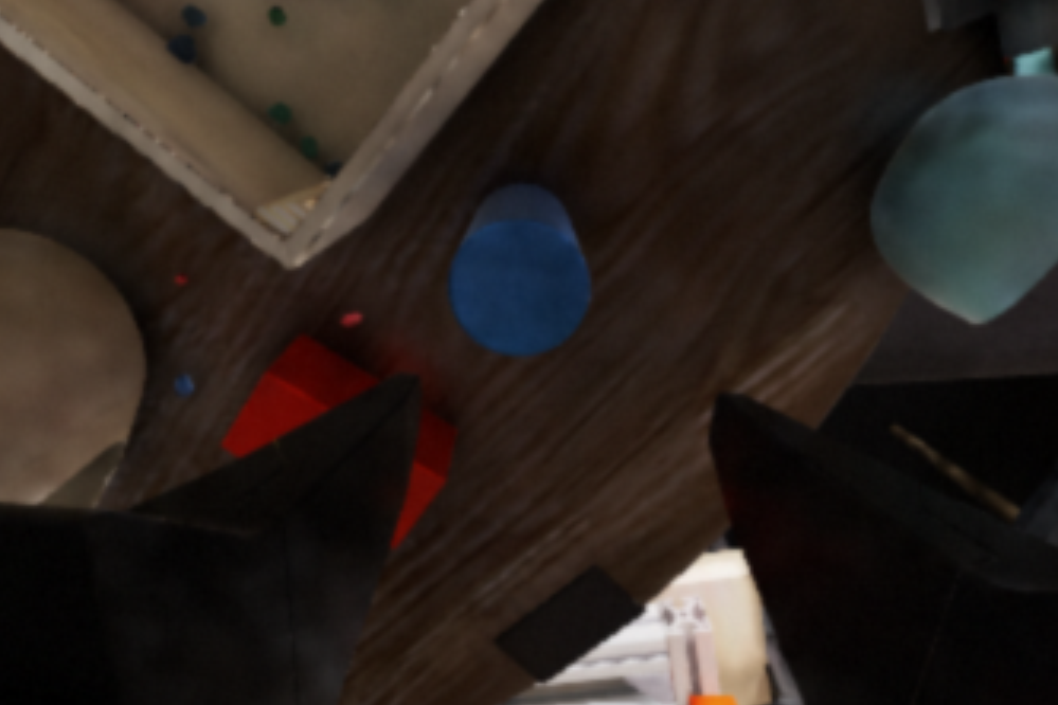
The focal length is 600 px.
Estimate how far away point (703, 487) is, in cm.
20.2
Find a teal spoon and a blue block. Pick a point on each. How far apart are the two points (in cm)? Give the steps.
Teal spoon: at (961, 169), depth ≈ 12.9 cm
Blue block: at (506, 249), depth ≈ 12.2 cm
Gap across the image ≈ 9.9 cm
Depth gap = 12.9 - 12.2 = 0.7 cm
Total distance = √(gap across the image² + depth gap²) = √(9.9² + 0.7²) = 9.9 cm
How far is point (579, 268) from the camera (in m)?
0.122
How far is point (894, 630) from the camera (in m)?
0.061
